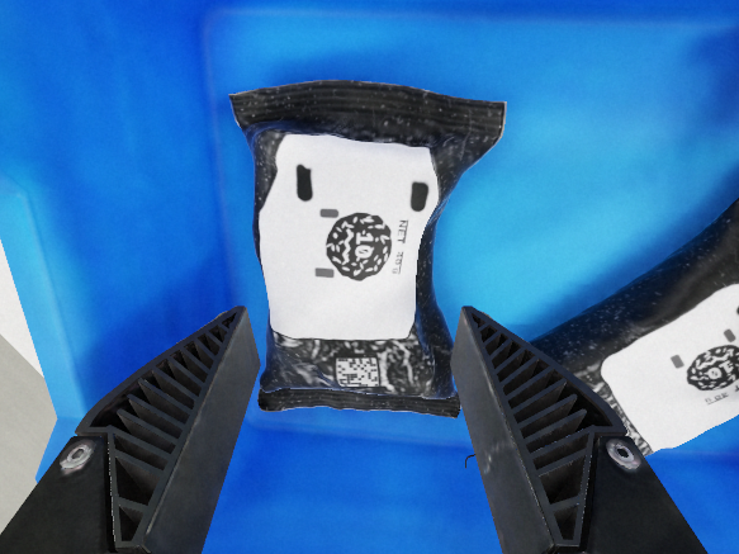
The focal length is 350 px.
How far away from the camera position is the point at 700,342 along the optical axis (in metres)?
0.12

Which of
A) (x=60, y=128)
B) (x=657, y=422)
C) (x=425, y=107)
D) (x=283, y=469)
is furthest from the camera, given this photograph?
(x=283, y=469)

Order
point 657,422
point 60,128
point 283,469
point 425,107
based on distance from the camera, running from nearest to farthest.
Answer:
point 60,128, point 425,107, point 657,422, point 283,469

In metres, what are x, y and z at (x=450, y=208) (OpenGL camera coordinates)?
(0.033, 0.028, -0.143)

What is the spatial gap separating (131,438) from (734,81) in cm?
21.0

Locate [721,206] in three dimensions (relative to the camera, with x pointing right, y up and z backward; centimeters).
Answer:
(13.8, 2.8, -13.8)

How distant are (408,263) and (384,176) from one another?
3.1 cm

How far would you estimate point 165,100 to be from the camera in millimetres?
113

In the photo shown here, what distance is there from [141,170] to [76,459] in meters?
0.08

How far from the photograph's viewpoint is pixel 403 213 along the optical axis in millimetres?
115

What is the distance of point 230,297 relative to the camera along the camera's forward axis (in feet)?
0.52

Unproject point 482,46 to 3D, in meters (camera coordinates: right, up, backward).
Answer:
(0.040, 0.081, -0.124)

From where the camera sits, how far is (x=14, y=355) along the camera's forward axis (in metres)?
1.09

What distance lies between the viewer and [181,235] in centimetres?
12.7

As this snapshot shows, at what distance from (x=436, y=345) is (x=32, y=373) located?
4.969 ft

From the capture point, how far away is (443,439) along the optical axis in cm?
18.1

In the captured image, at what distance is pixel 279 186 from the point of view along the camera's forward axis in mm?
109

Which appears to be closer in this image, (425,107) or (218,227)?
(425,107)

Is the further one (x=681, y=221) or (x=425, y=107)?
(x=681, y=221)

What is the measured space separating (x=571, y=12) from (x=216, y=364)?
0.16 meters

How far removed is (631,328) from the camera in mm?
126

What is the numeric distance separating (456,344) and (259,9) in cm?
13.3
